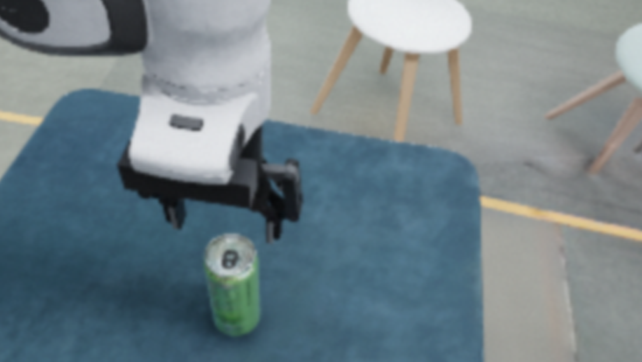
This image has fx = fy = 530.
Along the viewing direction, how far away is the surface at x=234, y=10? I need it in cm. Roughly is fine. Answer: 33 cm
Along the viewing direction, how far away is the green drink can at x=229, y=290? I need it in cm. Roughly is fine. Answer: 58 cm
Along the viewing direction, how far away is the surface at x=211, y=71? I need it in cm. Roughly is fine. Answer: 36 cm
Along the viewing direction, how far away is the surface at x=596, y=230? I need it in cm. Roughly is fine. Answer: 182 cm
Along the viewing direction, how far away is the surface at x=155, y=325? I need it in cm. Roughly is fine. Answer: 67 cm
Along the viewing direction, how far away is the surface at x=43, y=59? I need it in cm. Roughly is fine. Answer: 220 cm
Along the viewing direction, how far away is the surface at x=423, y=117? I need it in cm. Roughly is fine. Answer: 216 cm
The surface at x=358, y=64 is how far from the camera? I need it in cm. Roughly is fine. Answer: 236 cm
